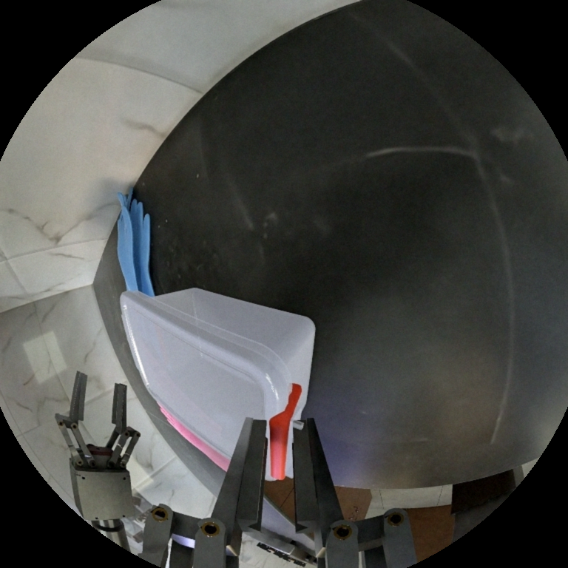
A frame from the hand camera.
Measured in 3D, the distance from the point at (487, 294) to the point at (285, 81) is 0.25m.
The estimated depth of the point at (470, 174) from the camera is 0.09m.
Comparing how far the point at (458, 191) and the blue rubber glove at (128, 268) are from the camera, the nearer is the point at (458, 191).
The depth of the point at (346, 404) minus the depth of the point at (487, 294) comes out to 0.08m.
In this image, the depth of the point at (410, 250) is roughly 0.13m.
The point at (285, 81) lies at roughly 0.14m from the camera.
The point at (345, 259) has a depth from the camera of 0.16m.
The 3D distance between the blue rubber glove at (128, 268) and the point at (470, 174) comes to 0.47m.
